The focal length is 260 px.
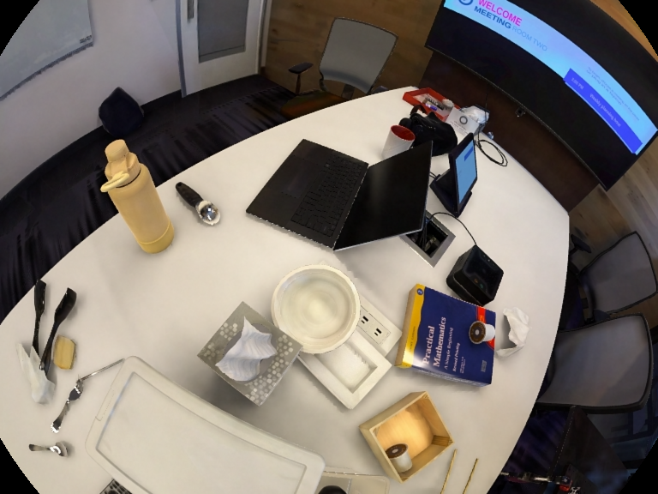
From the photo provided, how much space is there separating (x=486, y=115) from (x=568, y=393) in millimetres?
1313

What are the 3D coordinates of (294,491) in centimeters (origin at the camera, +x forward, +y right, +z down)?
(24.1, -4.7, 32.8)

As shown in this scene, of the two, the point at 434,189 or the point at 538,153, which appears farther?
the point at 538,153

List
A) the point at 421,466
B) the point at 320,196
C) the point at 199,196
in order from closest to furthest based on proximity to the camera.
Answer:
the point at 421,466 < the point at 199,196 < the point at 320,196

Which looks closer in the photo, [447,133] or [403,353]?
[403,353]

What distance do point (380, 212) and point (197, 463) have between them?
57.8 centimetres

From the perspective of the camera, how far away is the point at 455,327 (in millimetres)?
511

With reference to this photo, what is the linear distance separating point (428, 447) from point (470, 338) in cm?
25.3

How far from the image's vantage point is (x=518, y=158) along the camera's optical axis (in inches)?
44.98

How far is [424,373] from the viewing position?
0.477m

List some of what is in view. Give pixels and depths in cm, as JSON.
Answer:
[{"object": "white bowl", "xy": [323, 307], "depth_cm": 48.8}, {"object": "black laptop", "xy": [324, 173], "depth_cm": 71.3}, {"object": "chair", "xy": [364, 69], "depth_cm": 141.7}]

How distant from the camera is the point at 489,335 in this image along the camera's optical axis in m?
0.472

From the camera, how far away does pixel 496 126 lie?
114.1 cm

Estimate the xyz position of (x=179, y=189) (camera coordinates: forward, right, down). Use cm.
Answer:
(58.2, -38.0, -14.5)

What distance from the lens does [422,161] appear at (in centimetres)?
59.5

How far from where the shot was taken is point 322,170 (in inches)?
28.34

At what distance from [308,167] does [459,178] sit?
43.5 cm

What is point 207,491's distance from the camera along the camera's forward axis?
0.214 metres
